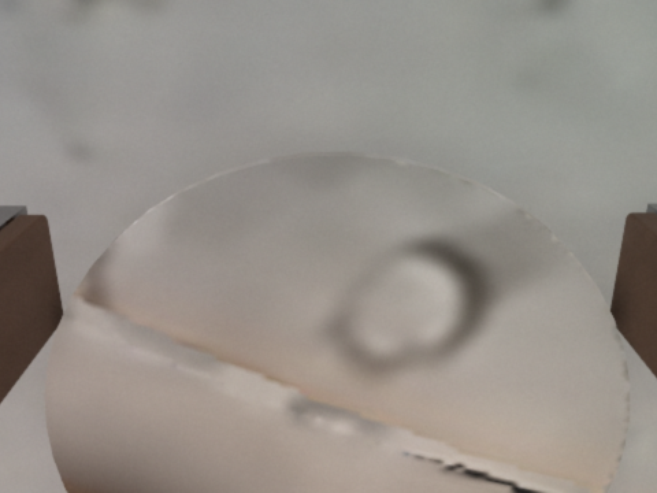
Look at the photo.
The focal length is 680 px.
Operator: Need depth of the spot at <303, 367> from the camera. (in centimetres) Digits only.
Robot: 8.8
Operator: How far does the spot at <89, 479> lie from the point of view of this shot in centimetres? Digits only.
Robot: 9.7
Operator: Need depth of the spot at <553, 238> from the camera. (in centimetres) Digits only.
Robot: 8.3
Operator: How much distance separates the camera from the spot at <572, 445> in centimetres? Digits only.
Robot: 9.4
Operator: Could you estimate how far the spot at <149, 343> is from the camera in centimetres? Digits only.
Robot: 8.8
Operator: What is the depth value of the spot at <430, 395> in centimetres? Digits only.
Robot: 9.0
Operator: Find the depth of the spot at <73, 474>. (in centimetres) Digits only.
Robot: 9.7
